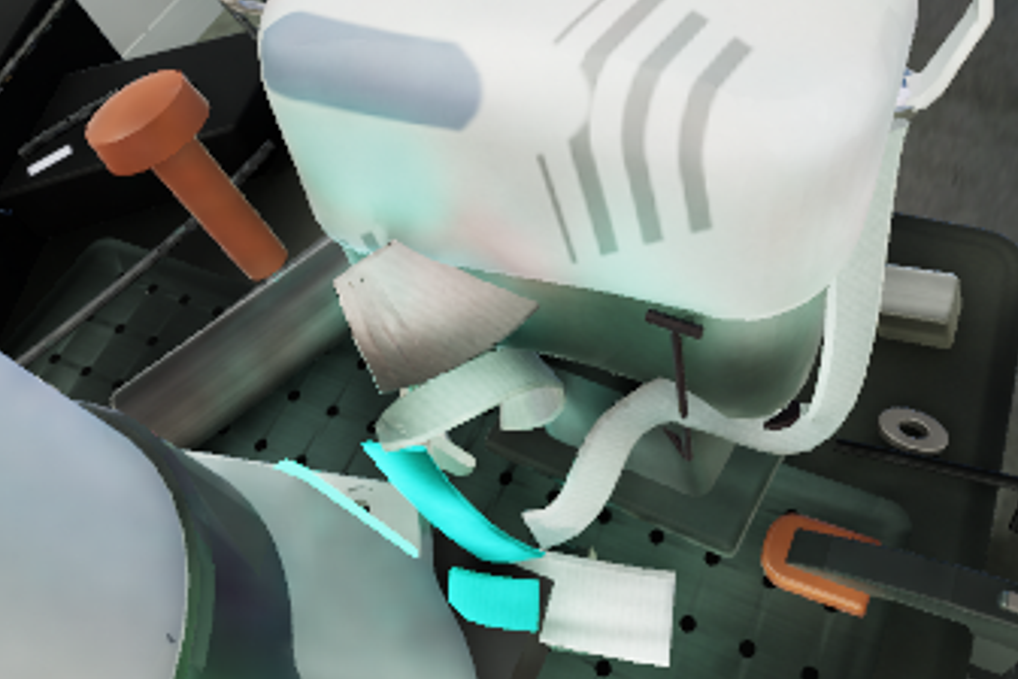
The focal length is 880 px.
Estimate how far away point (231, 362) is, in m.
0.399
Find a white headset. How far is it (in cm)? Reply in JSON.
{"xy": [616, 122], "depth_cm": 19.0}
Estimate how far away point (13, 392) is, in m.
0.141
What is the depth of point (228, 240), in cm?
24.5
